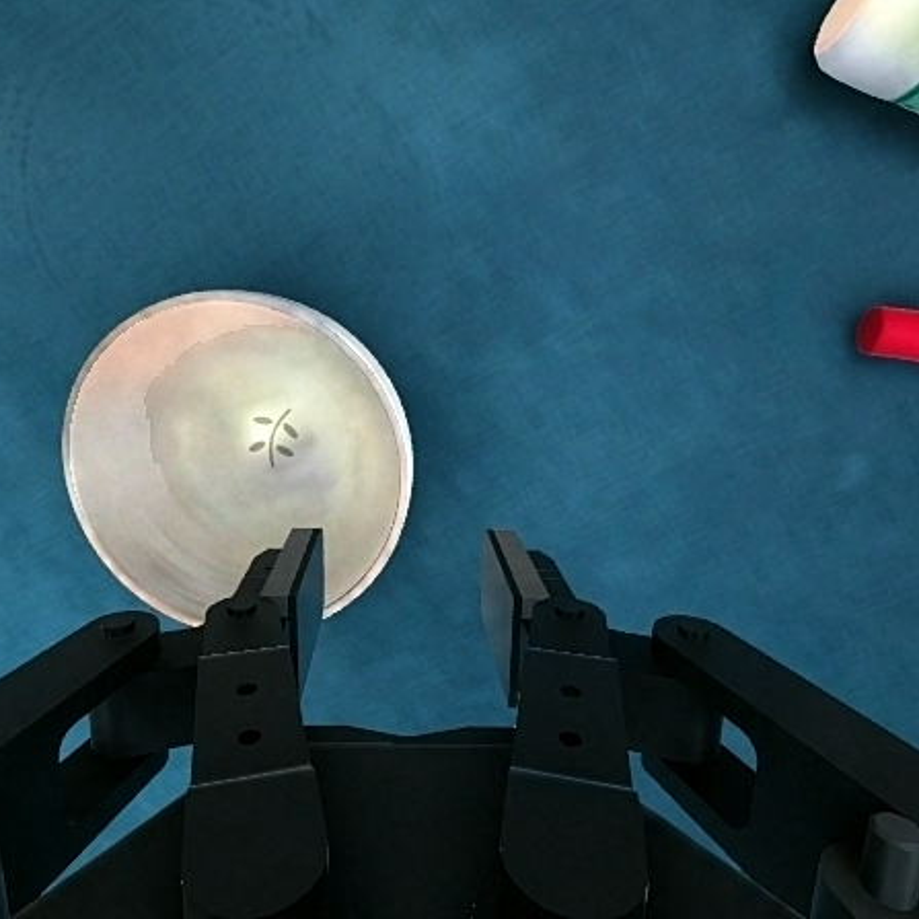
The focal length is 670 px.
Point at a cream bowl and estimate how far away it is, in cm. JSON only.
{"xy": [184, 414], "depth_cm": 26.0}
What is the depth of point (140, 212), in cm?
25.8
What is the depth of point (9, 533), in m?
0.30
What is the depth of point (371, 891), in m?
0.06
